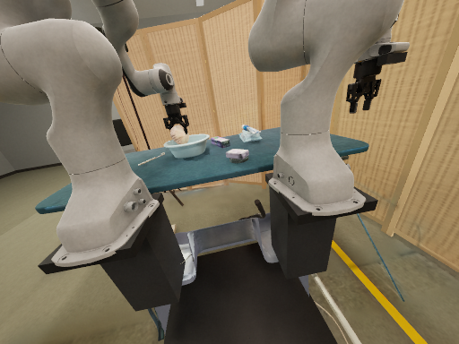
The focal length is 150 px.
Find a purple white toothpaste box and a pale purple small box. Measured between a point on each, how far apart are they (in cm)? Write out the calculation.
Purple white toothpaste box: pixel (221, 141), depth: about 92.2 cm
Pale purple small box: pixel (244, 152), depth: about 65.4 cm
Gap in the image plane: about 15.1 cm
Depth gap = 92.2 - 65.4 = 26.8 cm
Distance = sqrt(gap in the image plane^2 + depth gap^2) = sqrt(15.1^2 + 26.8^2) = 30.8 cm
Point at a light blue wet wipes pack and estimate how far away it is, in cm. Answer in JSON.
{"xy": [248, 135], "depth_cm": 96.9}
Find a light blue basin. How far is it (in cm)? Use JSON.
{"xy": [193, 145], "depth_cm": 80.3}
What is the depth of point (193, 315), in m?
0.653
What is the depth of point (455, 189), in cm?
73.1
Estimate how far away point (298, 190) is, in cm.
35.1
